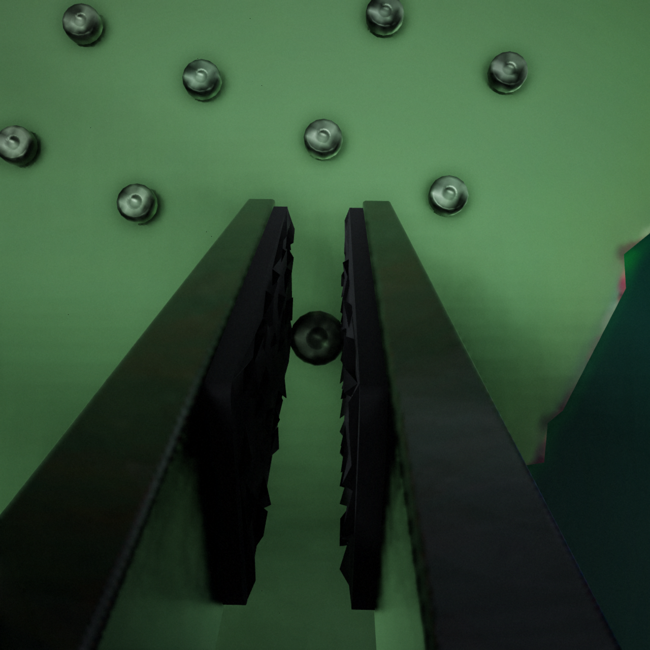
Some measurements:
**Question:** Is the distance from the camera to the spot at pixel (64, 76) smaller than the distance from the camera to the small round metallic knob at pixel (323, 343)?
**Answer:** No.

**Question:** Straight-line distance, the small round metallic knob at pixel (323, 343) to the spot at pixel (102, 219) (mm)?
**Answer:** Close to 73 mm.

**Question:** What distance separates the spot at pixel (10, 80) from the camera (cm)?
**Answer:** Somewhere near 14 cm.

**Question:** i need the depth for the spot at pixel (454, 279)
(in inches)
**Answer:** It's roughly 5 in from the lens.

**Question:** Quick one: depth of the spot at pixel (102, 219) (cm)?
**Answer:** Around 14 cm.

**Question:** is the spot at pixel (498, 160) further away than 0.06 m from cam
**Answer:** Yes.

